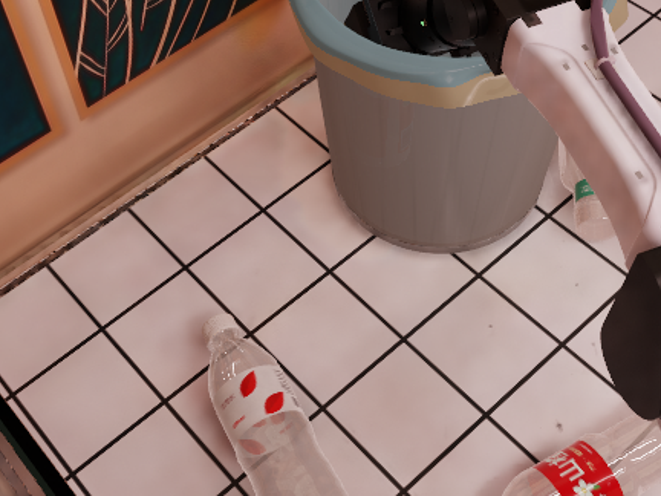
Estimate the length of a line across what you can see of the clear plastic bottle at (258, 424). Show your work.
True span ≈ 6.5 cm
Opposite edges: (229, 440), (299, 403)
Span in pixels = √((299 - 229)² + (440 - 403)²) = 79 px
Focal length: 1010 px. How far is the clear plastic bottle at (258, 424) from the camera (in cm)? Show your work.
Distance from the camera = focal length · true span / span in pixels = 1010 · 6.5 / 79 = 83.1 cm
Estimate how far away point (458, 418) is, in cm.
87.8
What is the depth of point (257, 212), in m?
1.031
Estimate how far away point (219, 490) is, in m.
0.855
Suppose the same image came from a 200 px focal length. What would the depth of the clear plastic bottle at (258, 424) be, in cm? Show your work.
Distance from the camera = focal length · true span / span in pixels = 200 · 6.5 / 79 = 16.5 cm
